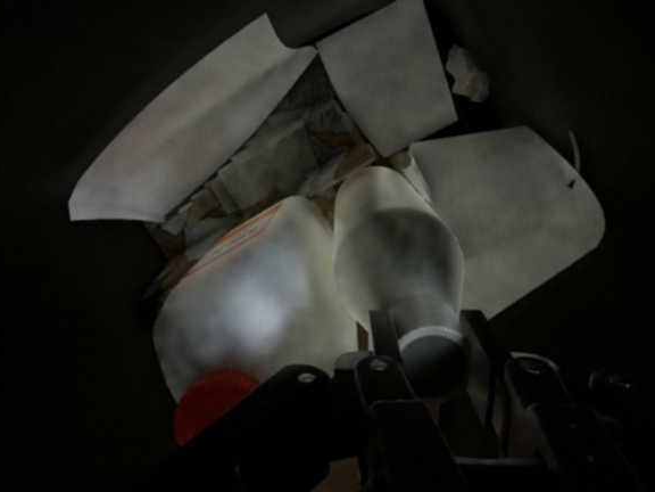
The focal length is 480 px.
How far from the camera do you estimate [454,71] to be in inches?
15.25

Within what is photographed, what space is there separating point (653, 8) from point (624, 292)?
122 mm

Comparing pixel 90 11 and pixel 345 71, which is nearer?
pixel 90 11

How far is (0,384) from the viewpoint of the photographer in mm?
240

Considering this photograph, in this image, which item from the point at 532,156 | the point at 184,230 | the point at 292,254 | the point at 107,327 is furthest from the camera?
the point at 184,230

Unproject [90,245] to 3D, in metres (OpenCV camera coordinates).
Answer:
(-0.177, 0.000, 0.351)

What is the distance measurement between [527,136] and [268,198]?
8.19 inches

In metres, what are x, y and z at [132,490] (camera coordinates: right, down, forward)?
(-0.033, 0.041, 0.080)

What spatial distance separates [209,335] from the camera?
0.207 m

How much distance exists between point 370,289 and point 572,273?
13.3cm

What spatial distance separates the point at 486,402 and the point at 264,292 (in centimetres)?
11.4

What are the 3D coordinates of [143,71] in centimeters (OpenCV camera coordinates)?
(-10.0, -9.5, 25.8)

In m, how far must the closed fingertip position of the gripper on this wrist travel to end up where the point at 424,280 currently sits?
0.021

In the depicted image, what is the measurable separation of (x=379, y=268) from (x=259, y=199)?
23.3 centimetres

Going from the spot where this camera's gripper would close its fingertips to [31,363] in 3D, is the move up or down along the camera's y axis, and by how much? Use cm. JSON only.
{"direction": "down", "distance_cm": 3.4}

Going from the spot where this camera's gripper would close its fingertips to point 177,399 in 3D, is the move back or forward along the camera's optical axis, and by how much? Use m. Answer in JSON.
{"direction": "forward", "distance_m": 0.044}

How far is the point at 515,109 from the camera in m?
0.384

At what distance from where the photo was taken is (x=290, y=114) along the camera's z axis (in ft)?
1.319

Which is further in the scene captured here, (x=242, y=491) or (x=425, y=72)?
(x=425, y=72)

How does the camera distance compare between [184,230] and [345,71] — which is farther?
[184,230]

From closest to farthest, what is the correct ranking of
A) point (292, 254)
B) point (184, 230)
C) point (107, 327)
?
point (292, 254)
point (107, 327)
point (184, 230)

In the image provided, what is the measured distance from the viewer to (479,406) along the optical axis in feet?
0.458

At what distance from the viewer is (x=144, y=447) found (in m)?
0.298

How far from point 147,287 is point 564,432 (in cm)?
36.0

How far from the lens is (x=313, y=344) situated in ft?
0.730

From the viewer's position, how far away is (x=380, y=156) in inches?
16.06

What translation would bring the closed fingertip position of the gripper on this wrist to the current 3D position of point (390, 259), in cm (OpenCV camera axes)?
(-0.8, -2.6, 2.5)
